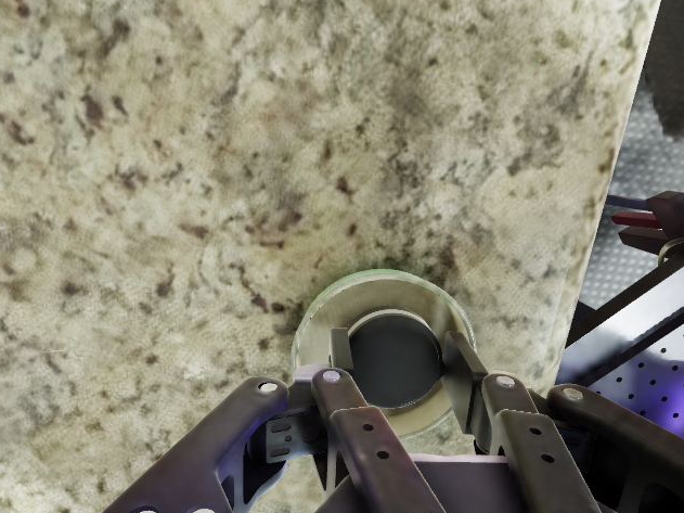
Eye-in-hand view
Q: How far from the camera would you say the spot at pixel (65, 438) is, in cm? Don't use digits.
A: eighteen centimetres
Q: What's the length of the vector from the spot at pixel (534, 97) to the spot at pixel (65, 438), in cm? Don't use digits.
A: twenty-five centimetres
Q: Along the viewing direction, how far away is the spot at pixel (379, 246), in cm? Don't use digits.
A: seventeen centimetres
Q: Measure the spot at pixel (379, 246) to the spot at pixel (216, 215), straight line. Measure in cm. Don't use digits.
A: seven centimetres
